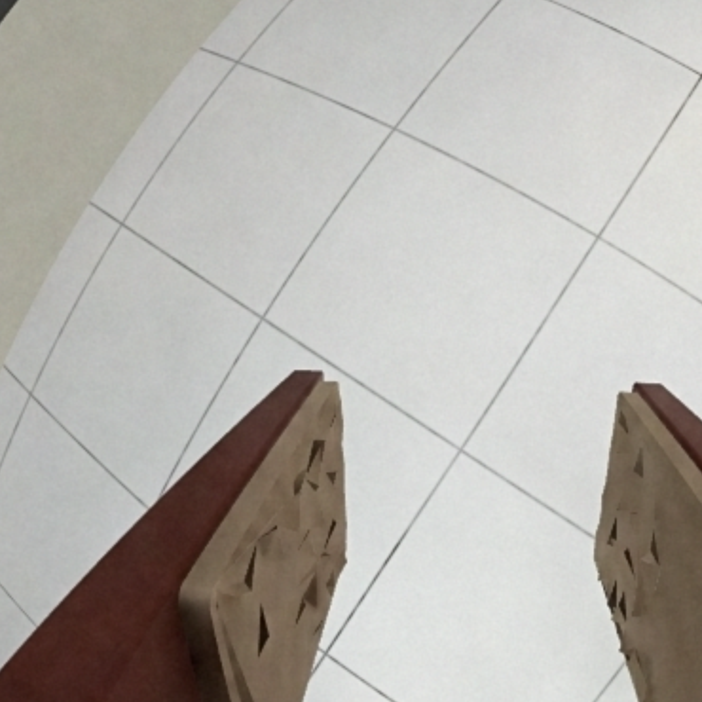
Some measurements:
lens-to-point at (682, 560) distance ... 1.5 in
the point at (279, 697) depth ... 1.6 in
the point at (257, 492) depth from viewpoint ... 1.6 in
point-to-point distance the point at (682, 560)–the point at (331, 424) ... 1.4 in
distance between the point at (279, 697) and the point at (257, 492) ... 0.6 in
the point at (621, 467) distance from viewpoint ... 2.2 in
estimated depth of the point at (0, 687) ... 0.9 in
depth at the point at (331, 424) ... 2.4 in
